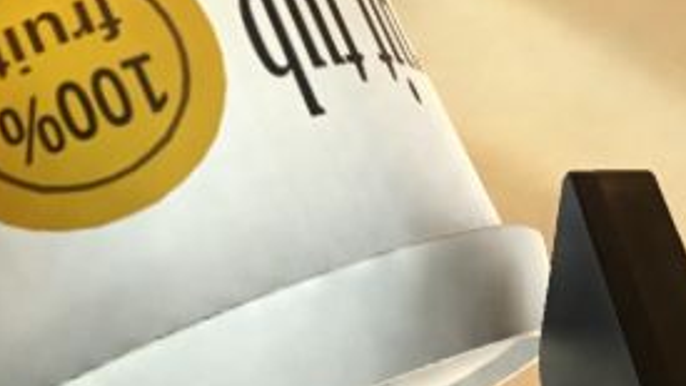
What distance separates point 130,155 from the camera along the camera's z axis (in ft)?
0.404

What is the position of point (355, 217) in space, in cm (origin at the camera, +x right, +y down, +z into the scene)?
(0.1, 0.2, 12.8)

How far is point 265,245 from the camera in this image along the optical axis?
0.404 feet

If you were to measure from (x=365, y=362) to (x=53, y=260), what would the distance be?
2.6 cm

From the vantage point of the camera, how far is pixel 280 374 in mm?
118

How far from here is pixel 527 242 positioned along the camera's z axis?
0.462 ft

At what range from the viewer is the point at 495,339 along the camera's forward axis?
13.0cm

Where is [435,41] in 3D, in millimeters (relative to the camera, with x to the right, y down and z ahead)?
(14, -23, 233)

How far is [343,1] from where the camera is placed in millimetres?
141

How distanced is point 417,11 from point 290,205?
110mm

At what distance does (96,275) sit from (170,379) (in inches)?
0.44

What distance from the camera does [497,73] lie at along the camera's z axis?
237mm

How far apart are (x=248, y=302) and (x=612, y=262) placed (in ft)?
0.094

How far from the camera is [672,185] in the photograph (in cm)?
25.1

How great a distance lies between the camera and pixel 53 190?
12.2 centimetres

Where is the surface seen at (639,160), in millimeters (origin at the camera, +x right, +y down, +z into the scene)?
(48, -5, 248)

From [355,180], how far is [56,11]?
0.029m
